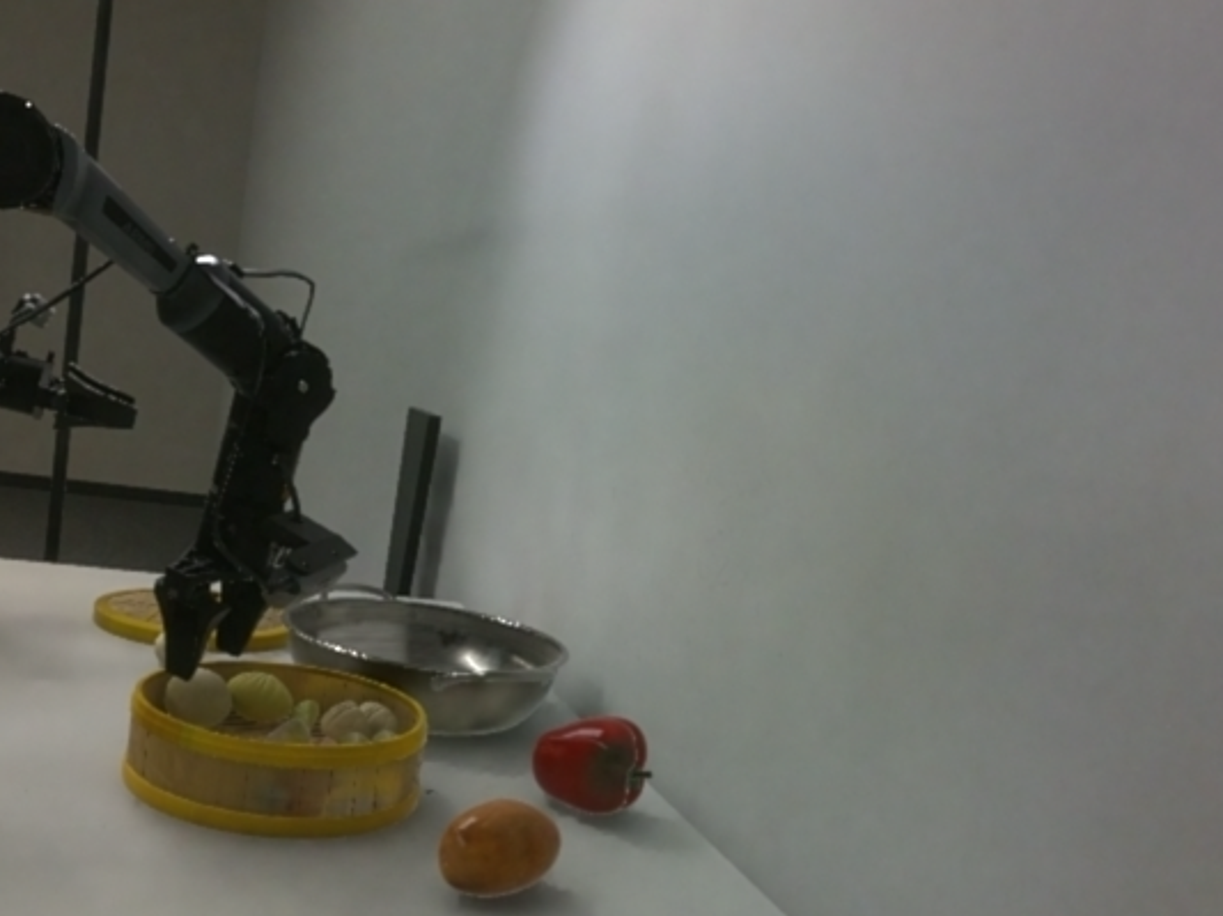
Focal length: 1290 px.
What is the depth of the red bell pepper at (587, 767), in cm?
101.8
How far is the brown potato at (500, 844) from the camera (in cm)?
82.0
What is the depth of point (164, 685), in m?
1.001
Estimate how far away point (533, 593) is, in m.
1.499
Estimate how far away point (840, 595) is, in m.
0.866
